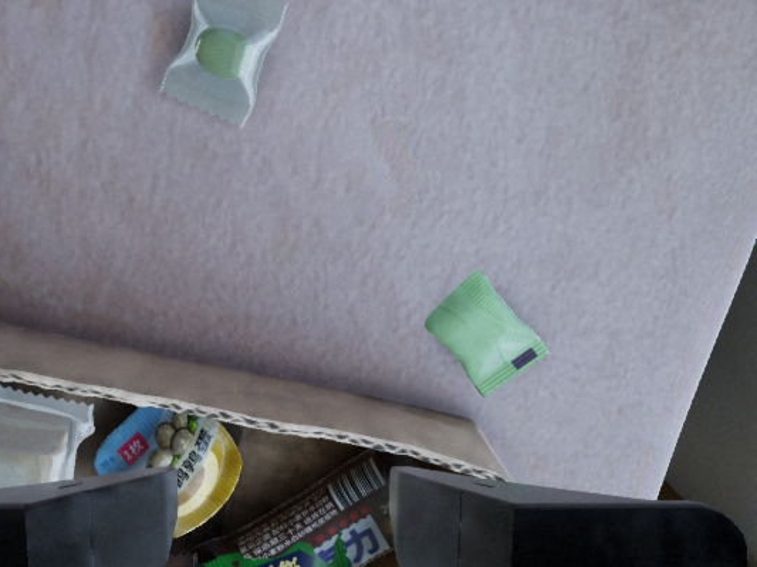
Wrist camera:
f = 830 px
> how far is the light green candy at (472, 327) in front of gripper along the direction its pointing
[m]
About 0.108 m
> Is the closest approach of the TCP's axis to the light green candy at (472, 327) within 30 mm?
Nope
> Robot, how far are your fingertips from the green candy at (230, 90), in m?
About 0.126 m
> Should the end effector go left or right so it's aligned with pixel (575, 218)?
Right
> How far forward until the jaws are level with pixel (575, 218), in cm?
About 11.1 cm
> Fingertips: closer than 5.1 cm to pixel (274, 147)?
Nope
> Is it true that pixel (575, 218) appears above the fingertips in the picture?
Yep
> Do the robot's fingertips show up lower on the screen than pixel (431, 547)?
Nope
